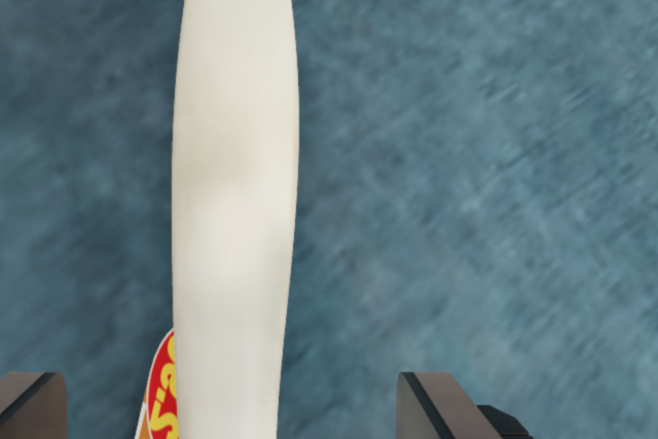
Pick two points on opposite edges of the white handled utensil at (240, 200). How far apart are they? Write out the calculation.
Actual size ~ 2.2 cm
Edges: (171, 196), (295, 204)
Size in the image = sqrt((295 - 171)**2 + (204 - 196)**2) = 124 px
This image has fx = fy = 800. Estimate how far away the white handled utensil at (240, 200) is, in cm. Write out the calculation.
Distance from the camera = focal length * actual size / size in the image = 800 * 2.2 / 124 = 14.2 cm
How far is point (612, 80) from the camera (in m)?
0.196
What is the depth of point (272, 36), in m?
0.151
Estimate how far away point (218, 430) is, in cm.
13.2
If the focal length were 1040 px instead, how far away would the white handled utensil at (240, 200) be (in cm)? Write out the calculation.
Distance from the camera = focal length * actual size / size in the image = 1040 * 2.2 / 124 = 18.5 cm
